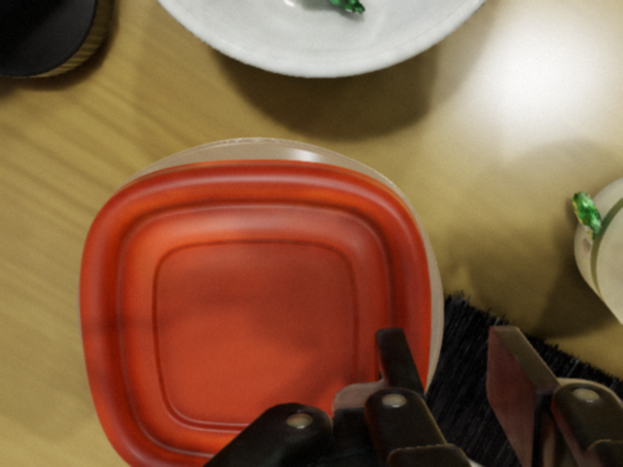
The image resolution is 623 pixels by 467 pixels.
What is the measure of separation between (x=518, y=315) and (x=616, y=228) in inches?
2.66

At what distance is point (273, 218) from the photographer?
0.191 m

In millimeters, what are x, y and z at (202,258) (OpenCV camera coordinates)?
(-34, 8, 196)

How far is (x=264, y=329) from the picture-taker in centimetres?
20.1

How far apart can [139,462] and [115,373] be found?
1.28 inches

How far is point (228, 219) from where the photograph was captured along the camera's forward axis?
19.2 cm

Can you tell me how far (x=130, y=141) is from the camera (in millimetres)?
267

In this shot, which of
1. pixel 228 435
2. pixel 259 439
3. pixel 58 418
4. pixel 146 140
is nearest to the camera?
pixel 259 439

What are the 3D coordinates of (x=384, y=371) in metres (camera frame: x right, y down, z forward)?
(0.017, 0.031, 0.141)

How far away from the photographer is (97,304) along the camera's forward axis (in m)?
0.195

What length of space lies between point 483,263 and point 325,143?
8.9 cm

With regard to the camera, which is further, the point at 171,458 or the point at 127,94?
the point at 127,94

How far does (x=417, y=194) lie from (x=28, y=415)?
0.215 m

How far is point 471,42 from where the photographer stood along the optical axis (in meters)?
0.255

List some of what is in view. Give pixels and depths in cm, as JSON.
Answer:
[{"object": "wrapped mint", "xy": [592, 218], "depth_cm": 24.9}]

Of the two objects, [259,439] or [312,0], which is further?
[312,0]

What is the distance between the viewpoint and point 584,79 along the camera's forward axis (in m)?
0.258

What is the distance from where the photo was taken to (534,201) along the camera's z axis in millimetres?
272
